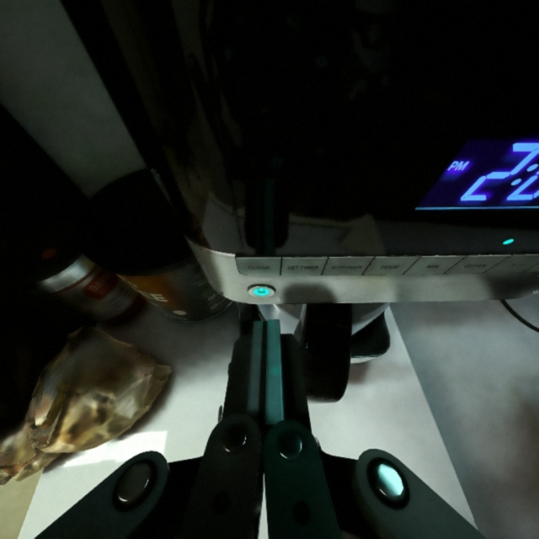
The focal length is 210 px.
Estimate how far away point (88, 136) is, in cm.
27.8
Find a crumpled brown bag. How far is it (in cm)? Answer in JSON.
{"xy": [107, 373], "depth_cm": 24.7}
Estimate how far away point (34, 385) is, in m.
0.255
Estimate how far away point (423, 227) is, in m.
0.061
